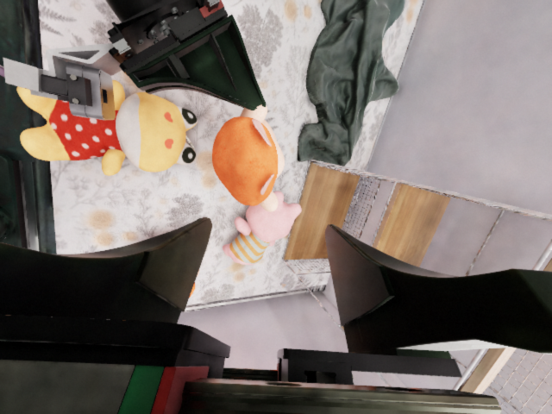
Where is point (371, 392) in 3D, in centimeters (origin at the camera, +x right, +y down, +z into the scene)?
(1.4, 2.8, 3.0)

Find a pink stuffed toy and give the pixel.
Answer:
(265,234)

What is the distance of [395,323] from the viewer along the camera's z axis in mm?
71

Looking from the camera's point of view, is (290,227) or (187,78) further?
(290,227)

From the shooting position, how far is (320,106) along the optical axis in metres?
0.46

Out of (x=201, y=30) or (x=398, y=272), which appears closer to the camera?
(x=398, y=272)

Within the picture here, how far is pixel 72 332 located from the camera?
2.7 centimetres

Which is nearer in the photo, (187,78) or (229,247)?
(187,78)

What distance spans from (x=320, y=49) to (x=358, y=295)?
49.3cm

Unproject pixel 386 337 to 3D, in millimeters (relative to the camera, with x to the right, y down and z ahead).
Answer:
(42, 50, 75)

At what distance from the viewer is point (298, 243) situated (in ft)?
1.91

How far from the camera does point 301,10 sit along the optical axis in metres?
0.39

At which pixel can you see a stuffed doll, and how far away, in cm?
[246, 174], 19.1 cm

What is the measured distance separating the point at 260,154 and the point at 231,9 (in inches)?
13.41

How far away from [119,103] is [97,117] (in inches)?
5.78

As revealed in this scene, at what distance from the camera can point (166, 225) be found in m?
0.42

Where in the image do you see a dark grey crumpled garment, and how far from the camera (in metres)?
(353, 71), 0.455 metres

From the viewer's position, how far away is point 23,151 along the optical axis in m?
0.30

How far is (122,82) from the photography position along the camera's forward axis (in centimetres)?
31.6

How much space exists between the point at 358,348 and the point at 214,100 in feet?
1.39
